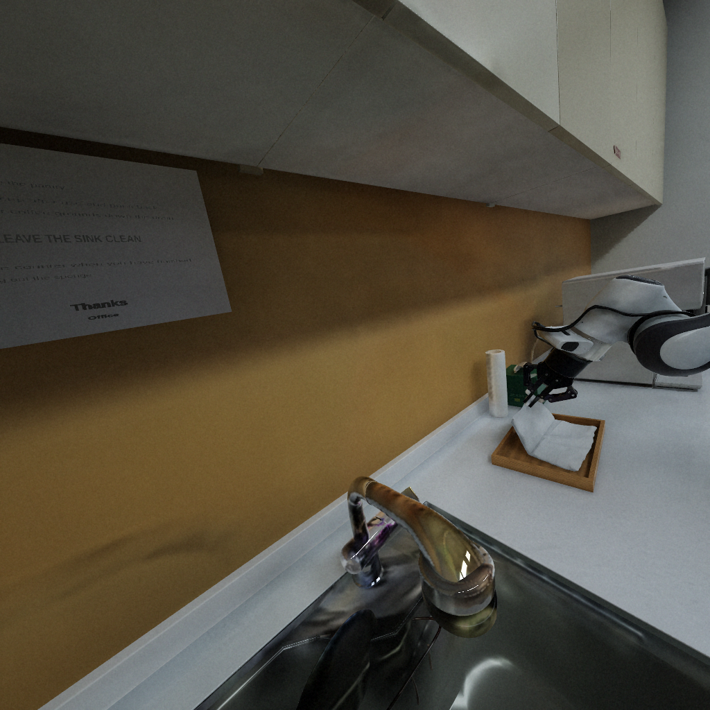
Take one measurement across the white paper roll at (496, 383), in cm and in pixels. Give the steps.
True size ≈ 22.3 cm
Opposite edges: (494, 349), (499, 417)
Apparent size = √((499 − 494)² + (417 − 349)²) = 68 px
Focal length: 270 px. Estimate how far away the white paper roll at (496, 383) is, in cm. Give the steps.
Depth = focal length × true size ÷ apparent size = 270 × 22.3 ÷ 68 = 88.5 cm
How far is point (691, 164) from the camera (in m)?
1.413
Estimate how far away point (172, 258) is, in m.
0.390
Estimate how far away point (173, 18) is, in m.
0.212
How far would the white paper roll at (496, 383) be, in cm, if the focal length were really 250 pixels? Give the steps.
Depth = focal length × true size ÷ apparent size = 250 × 22.3 ÷ 68 = 82.0 cm
